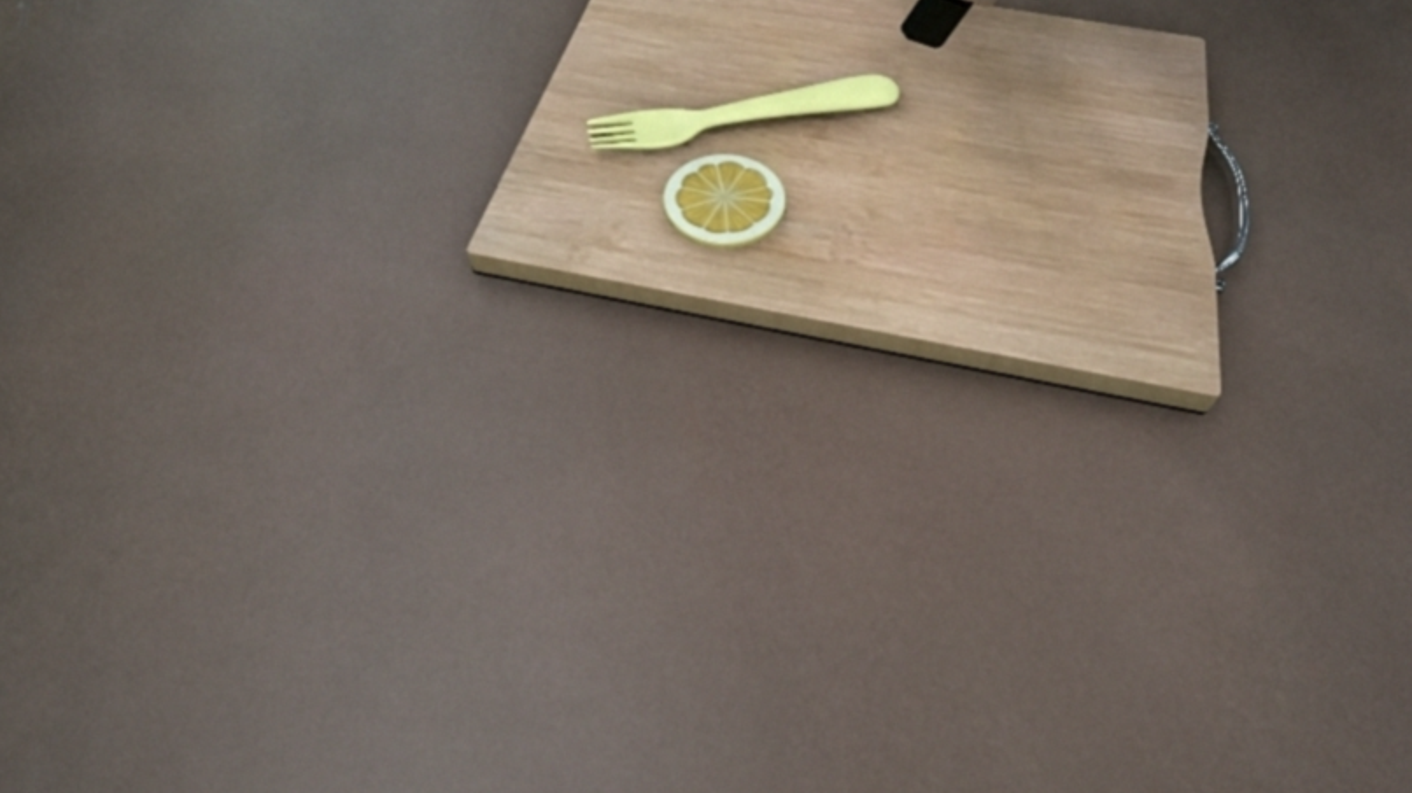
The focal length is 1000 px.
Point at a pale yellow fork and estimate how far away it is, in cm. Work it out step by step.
Pixel: (818, 98)
Endpoints: (588, 139), (898, 90)
Size in pixels = √((898 − 588)² + (139 − 90)²) = 314 px
Physical size ≈ 15.8 cm
Distance = focal length × physical size / size in pixels = 1000 × 15.8 / 314 = 50.3 cm
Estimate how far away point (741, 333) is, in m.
0.45
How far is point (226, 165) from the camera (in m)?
0.50
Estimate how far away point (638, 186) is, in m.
0.48
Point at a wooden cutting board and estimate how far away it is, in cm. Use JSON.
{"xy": [1106, 289], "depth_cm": 44.4}
